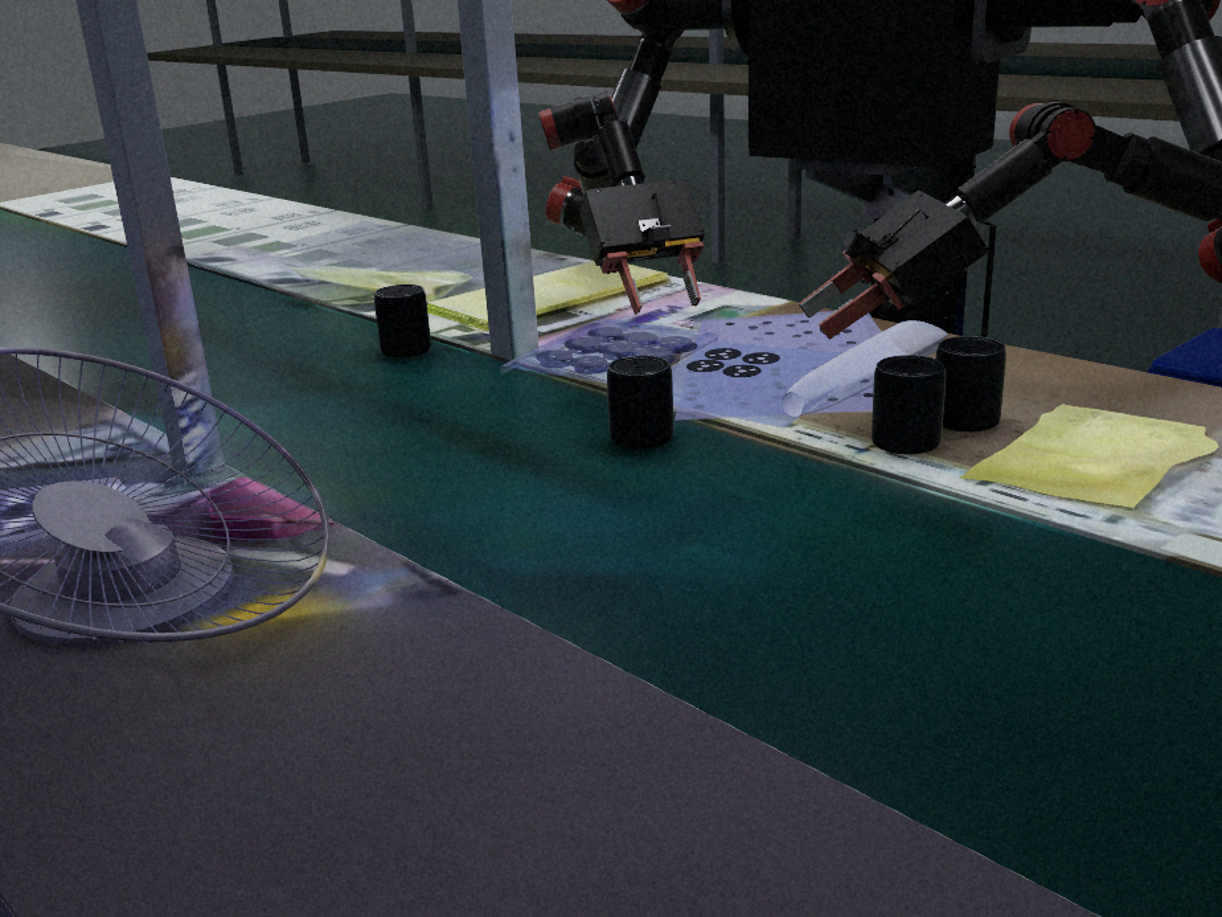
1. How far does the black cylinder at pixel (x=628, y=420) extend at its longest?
0.10 m
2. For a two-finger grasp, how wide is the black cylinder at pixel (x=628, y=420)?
0.07 m
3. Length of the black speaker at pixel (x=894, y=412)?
0.10 m
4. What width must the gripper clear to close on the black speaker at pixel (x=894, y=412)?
0.07 m
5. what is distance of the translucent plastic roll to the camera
1.37 m
